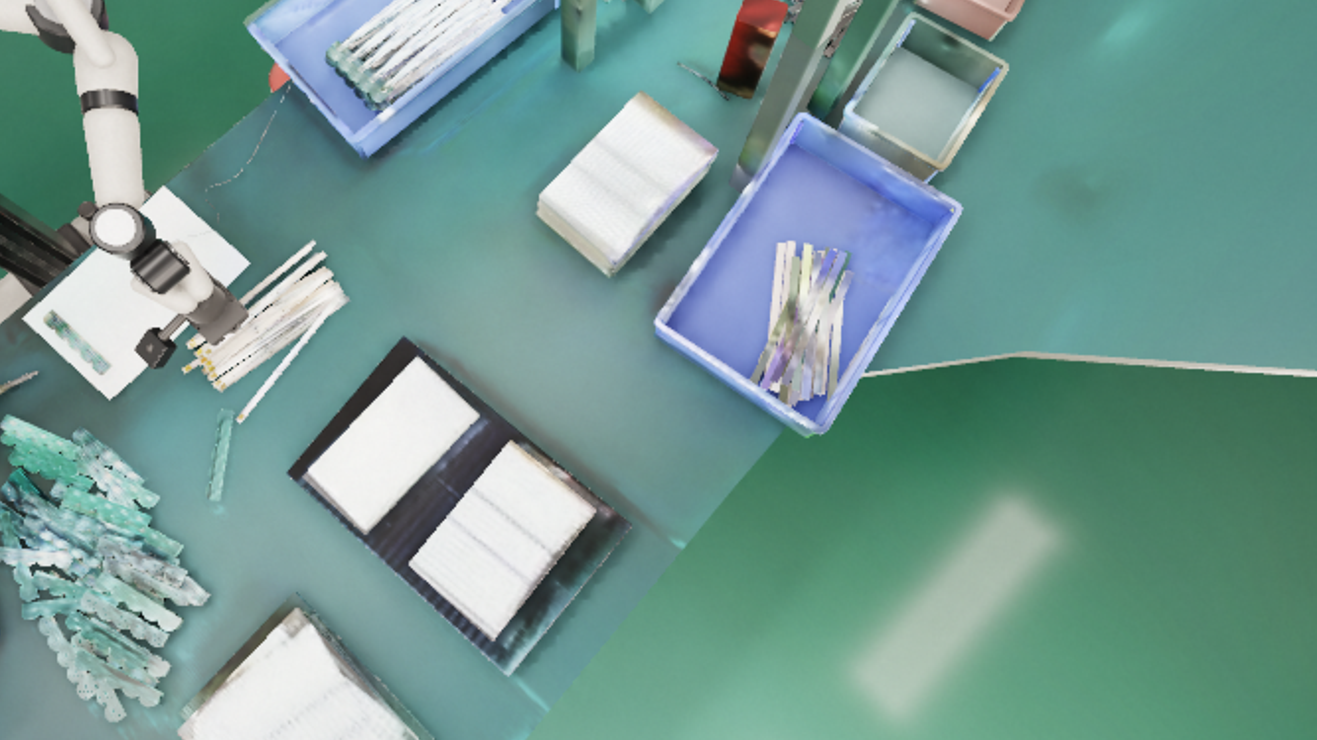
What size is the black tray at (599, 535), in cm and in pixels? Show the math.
Actual size ≈ 42.6 cm
Edge pixels: (339, 408), (570, 600)
Apparent size = √((570 - 339)² + (600 - 408)²) = 300 px
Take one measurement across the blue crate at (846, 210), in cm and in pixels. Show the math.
Actual size ≈ 28.9 cm
Edge pixels: (723, 222), (892, 326)
Apparent size = √((892 - 723)² + (326 - 222)²) = 198 px
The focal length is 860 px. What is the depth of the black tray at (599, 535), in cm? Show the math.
Depth = focal length × actual size / apparent size = 860 × 42.6 / 300 = 122.1 cm
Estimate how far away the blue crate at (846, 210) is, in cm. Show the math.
Depth = focal length × actual size / apparent size = 860 × 28.9 / 198 = 125.5 cm
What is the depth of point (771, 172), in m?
1.397
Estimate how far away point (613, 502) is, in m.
1.253
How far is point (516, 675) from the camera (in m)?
1.186
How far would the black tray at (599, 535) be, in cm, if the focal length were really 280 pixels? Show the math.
Depth = focal length × actual size / apparent size = 280 × 42.6 / 300 = 39.8 cm
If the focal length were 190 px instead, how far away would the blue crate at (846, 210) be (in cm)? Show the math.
Depth = focal length × actual size / apparent size = 190 × 28.9 / 198 = 27.7 cm
